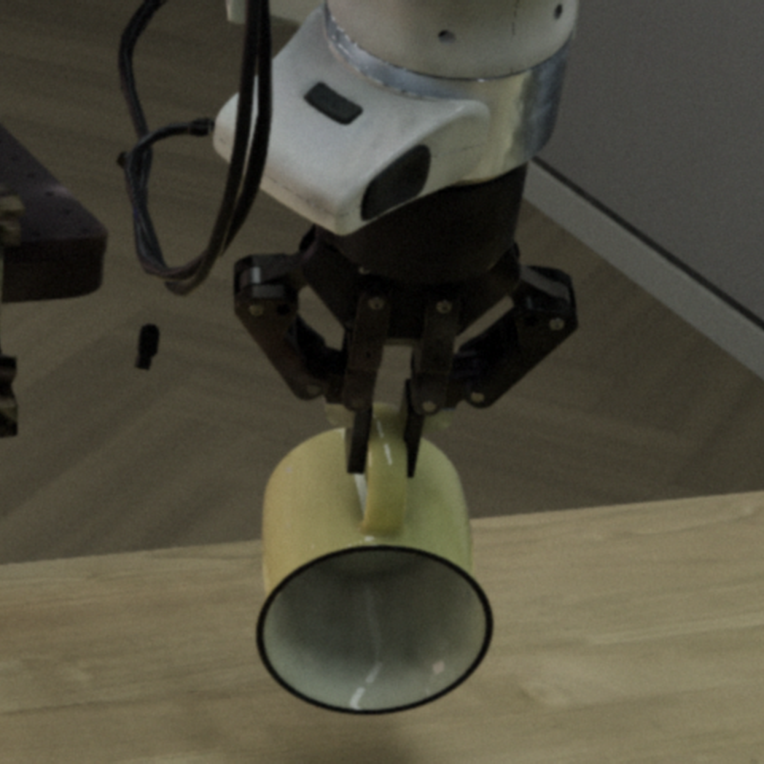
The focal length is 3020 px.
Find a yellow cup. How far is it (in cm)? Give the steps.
Position in the image: (384, 538)
Edge pixels: (327, 431), (394, 713)
Span in the image = sqrt((394 - 327)**2 + (713 - 431)**2) = 290 px
True span ~ 12.0 cm
Distance = focal length * true span / span in the image = 3020 * 12.0 / 290 = 125.0 cm
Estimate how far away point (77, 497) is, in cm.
317.6
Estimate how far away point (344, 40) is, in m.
1.051
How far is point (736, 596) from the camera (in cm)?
147.3
